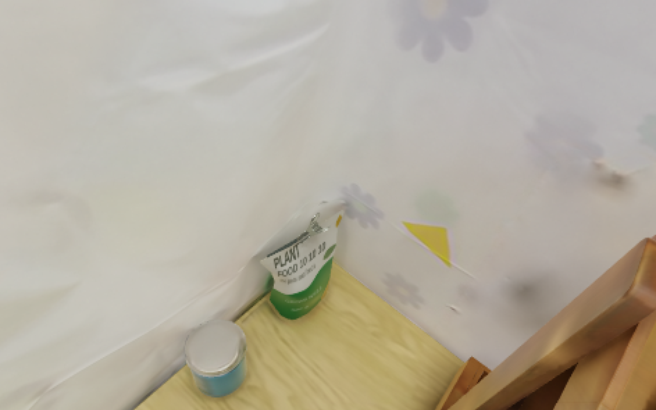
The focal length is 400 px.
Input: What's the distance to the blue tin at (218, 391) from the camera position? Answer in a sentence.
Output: I'd say 493 mm.
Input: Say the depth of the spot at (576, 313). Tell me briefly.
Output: Looks like 229 mm.
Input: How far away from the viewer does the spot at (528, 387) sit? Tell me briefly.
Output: Roughly 256 mm from the viewpoint.
